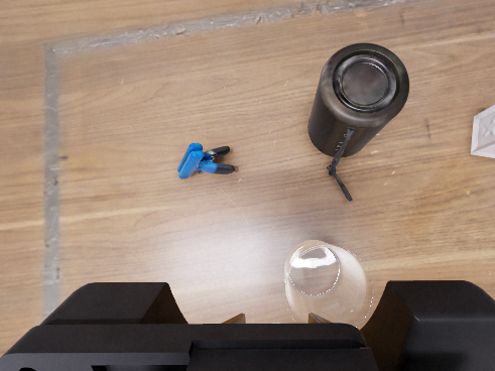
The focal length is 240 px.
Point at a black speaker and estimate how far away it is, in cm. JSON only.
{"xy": [339, 108], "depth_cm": 20.5}
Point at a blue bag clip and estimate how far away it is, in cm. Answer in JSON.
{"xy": [193, 161], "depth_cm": 25.0}
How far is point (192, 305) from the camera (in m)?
0.288
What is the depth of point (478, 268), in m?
0.283
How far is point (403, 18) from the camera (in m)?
0.325
